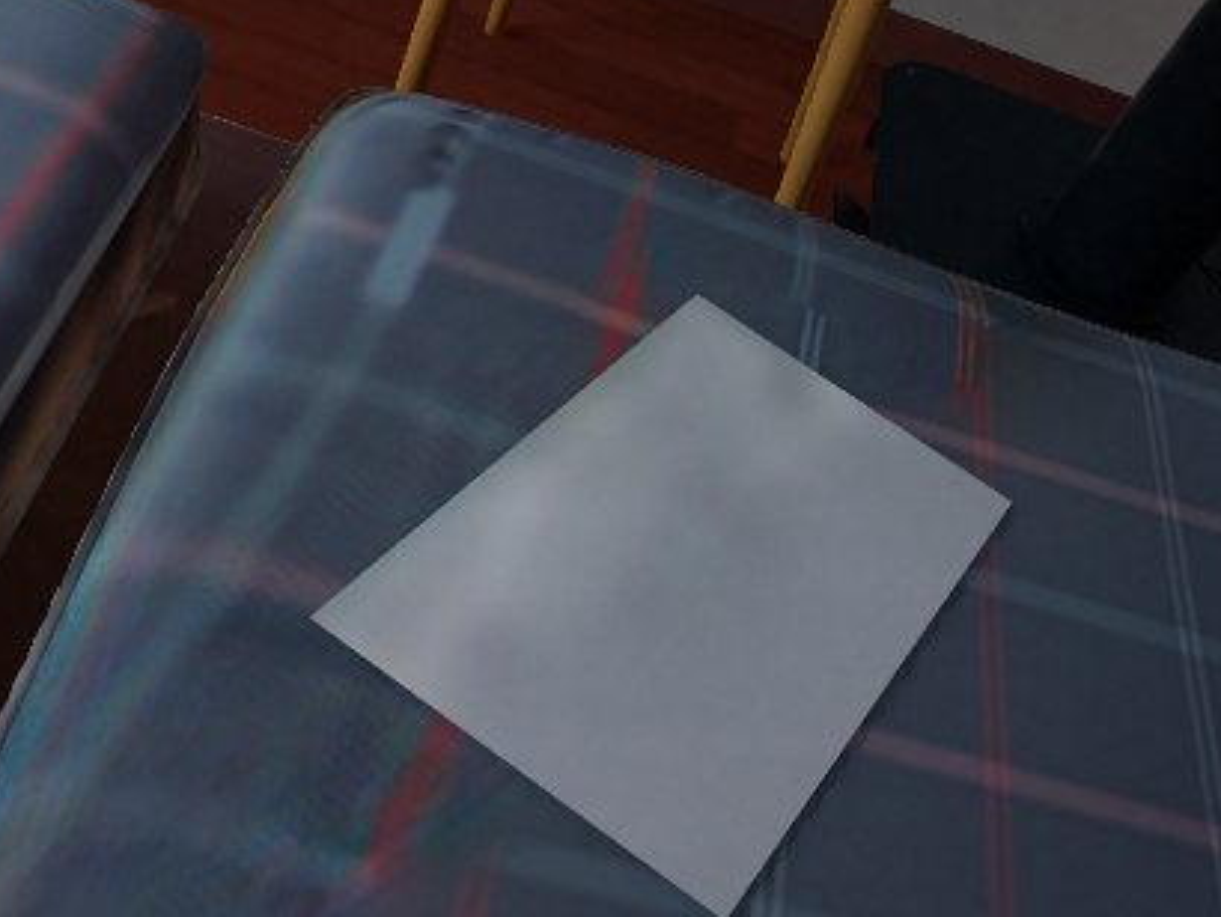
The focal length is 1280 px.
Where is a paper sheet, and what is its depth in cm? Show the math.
Pixel: (576, 641)
Opposite edges: (499, 458), (868, 711)
Size in pixels = √((868 - 499)² + (711 - 458)²) = 447 px
True size ≈ 20.9 cm
Distance = focal length × true size / size in pixels = 1280 × 20.9 / 447 = 59.8 cm
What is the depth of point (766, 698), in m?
0.576
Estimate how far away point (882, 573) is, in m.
0.642
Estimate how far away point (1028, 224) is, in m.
1.374
